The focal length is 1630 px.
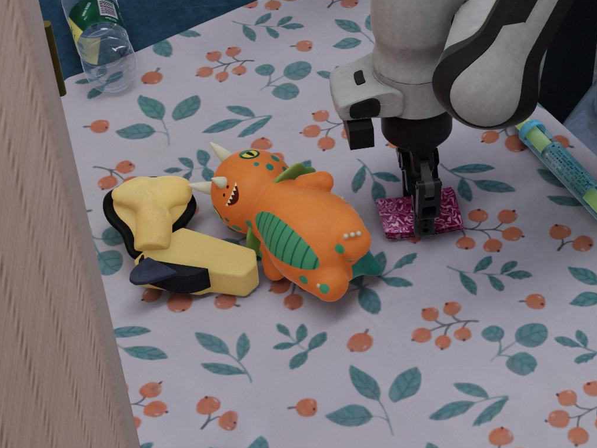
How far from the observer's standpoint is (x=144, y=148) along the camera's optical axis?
1.900m

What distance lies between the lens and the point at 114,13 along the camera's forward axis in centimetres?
197.9

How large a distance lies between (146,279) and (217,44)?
431mm

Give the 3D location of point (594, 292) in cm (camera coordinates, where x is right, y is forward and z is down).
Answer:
(31.2, 172.1, 7.2)

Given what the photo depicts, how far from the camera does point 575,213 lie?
179.7cm

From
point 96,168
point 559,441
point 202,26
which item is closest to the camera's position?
point 559,441

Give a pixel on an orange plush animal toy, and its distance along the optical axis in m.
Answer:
(327, 241), 1.667 m

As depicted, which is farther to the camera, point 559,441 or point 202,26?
point 202,26

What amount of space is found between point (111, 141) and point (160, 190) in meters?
0.173

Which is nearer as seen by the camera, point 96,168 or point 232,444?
point 232,444

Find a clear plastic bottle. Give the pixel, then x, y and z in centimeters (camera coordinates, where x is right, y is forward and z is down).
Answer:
[113, 75], at (-22.0, 194.0, -17.6)

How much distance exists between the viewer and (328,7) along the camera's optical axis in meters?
2.053

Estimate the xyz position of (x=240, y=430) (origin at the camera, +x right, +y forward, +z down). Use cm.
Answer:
(-5.7, 162.4, 20.6)

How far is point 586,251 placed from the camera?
5.773ft

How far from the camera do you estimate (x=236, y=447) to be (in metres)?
1.610

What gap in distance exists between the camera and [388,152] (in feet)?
6.153

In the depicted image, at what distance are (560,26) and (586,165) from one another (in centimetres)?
36.5

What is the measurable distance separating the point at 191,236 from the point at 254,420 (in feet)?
0.752

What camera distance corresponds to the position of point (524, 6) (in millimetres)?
1449
